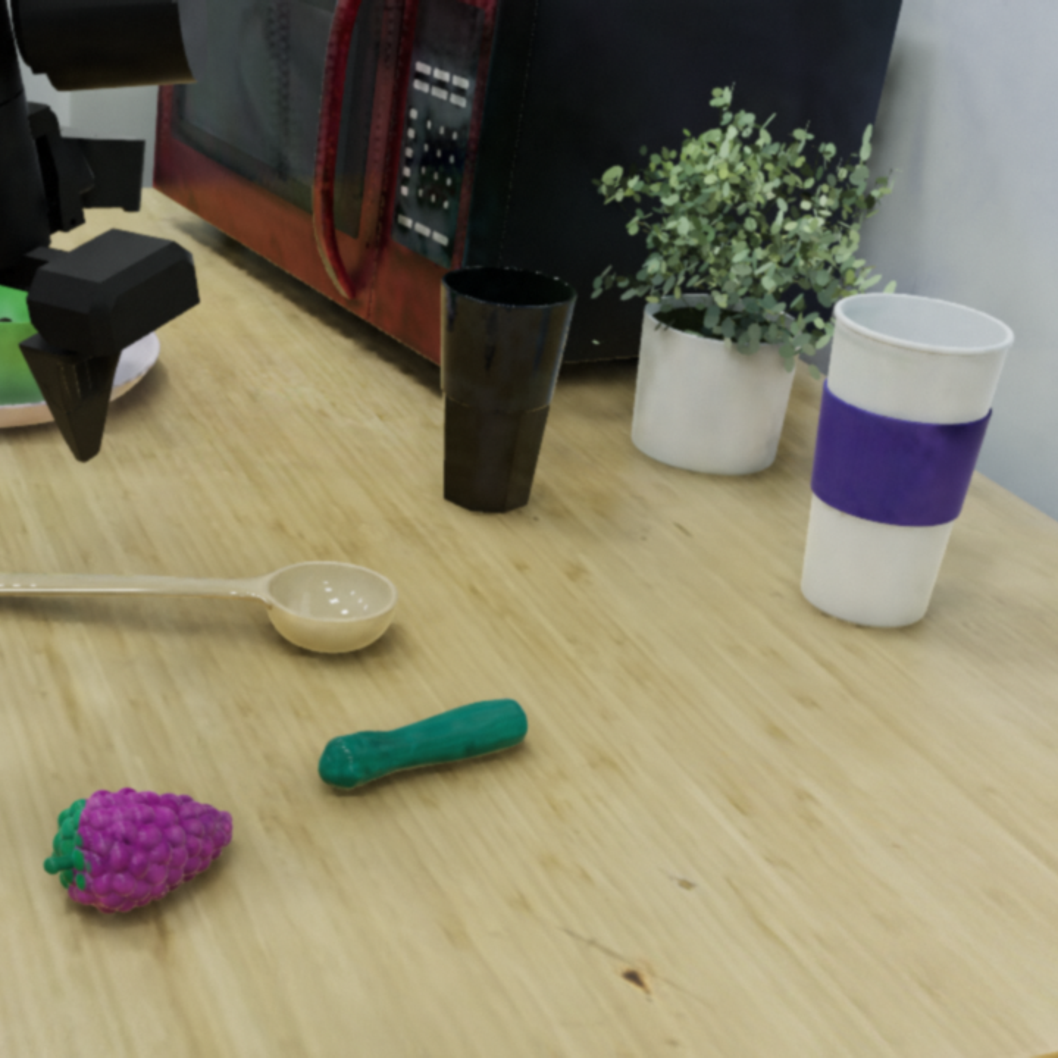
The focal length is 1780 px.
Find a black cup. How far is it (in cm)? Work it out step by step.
Position in the image: (501, 369)
Edge pixels: (508, 267), (508, 512)
Apparent span = 512 − 267 = 245 px
Physical span ≈ 14.4 cm
Distance from the camera = focal length × physical span / apparent span = 1780 × 14.4 / 245 = 104.6 cm
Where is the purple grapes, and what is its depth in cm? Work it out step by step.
Position in the image: (166, 833)
Edge pixels: (53, 842), (210, 862)
Apparent span = √((210 − 53)² + (862 − 842)²) = 158 px
Physical span ≈ 6.2 cm
Distance from the camera = focal length × physical span / apparent span = 1780 × 6.2 / 158 = 69.8 cm
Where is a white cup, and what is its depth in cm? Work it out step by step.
Position in the image: (882, 569)
Edge pixels: (877, 627), (928, 298)
Apparent span = √((928 − 877)² + (627 − 298)²) = 333 px
Physical span ≈ 17.6 cm
Distance from the camera = focal length × physical span / apparent span = 1780 × 17.6 / 333 = 94.1 cm
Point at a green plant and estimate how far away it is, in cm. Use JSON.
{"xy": [684, 415], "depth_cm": 110.6}
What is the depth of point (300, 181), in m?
1.317
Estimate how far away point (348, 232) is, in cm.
126.5
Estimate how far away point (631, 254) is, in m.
1.212
